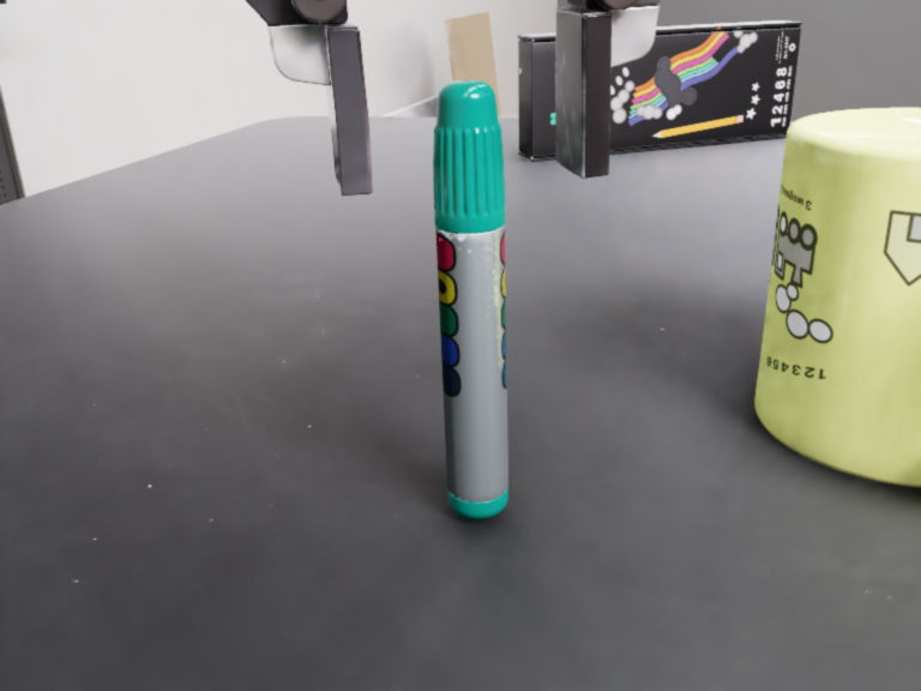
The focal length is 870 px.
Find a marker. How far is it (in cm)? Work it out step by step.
Position in the image: (481, 414)
Edge pixels: (442, 373), (507, 371)
Size in the image = sqrt((507 - 442)^2 + (373 - 371)^2) = 65 px
Real size: about 1.7 cm
Distance = focal length * real size / size in the image = 870 * 1.7 / 65 = 22.8 cm
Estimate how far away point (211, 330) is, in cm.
38.6
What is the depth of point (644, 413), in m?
0.301
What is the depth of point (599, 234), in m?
0.508
